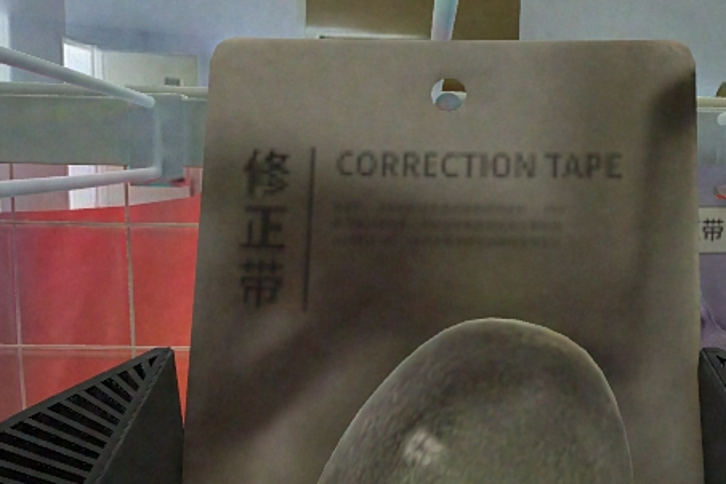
The peg hook at (x=146, y=130), left or right of the fingertips, and how much? Roughly is fine.
Answer: I'd say 12 cm left.
Along the approach axis, how far is the peg hook at (x=146, y=130) ahead of the jaws? Roughly is fine.
Answer: Estimated 25 cm.
